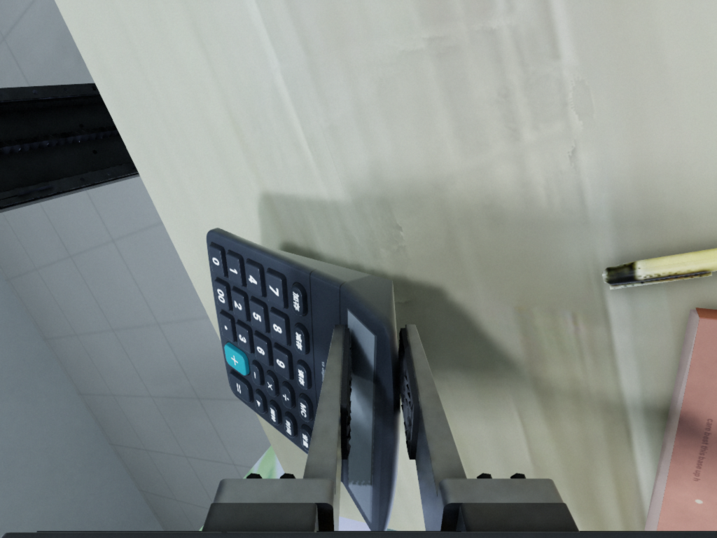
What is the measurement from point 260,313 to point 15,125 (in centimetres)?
57.0

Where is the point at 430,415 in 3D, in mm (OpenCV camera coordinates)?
(21, 43, 122)

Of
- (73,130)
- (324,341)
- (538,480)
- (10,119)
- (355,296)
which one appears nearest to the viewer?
(538,480)

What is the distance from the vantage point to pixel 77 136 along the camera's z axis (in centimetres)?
58.3

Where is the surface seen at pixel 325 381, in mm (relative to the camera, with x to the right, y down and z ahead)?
(-11, 37, 136)

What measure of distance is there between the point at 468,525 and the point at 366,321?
0.08 m

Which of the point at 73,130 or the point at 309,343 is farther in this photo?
the point at 73,130

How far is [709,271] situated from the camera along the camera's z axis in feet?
0.58

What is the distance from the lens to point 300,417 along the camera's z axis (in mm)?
226

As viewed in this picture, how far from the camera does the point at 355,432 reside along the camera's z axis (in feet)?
0.61

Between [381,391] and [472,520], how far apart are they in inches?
2.73

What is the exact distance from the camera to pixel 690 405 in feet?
0.66

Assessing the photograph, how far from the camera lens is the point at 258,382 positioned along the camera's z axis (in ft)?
0.79

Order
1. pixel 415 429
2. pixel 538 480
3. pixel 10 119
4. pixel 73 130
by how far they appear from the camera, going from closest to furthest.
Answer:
1. pixel 538 480
2. pixel 415 429
3. pixel 10 119
4. pixel 73 130

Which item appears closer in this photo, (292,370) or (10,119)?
(292,370)

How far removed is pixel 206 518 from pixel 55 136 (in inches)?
25.72

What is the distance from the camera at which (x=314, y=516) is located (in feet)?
0.29

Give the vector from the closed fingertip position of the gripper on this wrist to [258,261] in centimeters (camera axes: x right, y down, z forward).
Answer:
(-5.6, -3.8, 3.3)

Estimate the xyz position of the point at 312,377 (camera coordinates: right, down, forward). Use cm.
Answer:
(-2.3, 5.3, 20.5)

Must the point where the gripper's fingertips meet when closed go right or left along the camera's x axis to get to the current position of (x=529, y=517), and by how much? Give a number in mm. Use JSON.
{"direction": "right", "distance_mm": 30}

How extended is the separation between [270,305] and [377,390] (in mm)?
79

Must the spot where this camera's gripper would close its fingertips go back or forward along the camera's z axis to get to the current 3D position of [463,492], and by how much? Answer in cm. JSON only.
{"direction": "back", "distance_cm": 7.8}

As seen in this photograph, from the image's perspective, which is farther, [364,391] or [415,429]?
[364,391]

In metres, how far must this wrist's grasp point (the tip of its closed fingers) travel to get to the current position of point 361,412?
0.03

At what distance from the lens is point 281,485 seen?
0.311 ft

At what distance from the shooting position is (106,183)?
0.63 metres

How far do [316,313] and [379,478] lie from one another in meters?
0.07
